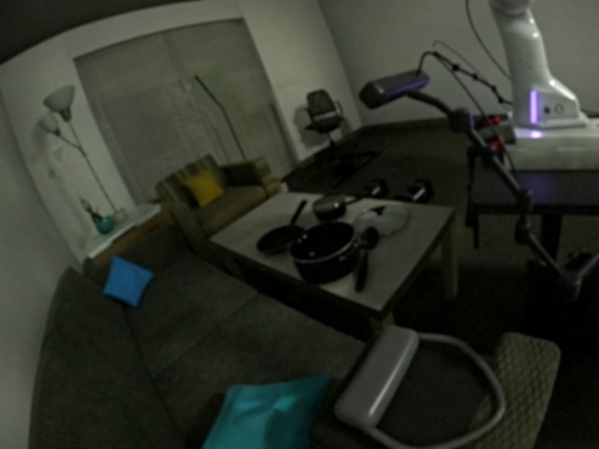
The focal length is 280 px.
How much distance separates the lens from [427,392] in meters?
0.320

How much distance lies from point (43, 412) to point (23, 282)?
828 mm

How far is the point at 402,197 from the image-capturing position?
185.7cm

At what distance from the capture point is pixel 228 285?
3.725 ft

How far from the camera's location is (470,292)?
1.121m

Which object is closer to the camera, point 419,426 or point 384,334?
point 419,426

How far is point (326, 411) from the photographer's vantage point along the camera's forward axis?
1.150ft

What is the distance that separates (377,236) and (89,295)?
1227 millimetres

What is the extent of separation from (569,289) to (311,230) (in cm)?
83.7

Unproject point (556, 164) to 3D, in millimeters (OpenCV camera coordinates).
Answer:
(579, -136, 446)

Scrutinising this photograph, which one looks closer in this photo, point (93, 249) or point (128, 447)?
point (128, 447)

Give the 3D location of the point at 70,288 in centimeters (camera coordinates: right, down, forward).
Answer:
(-93.8, 26.3, 88.1)

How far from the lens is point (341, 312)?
1.120 meters

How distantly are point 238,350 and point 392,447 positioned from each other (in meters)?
0.619

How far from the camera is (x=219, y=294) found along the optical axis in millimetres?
1098

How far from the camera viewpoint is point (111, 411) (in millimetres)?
436

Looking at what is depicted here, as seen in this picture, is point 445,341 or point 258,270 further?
point 258,270
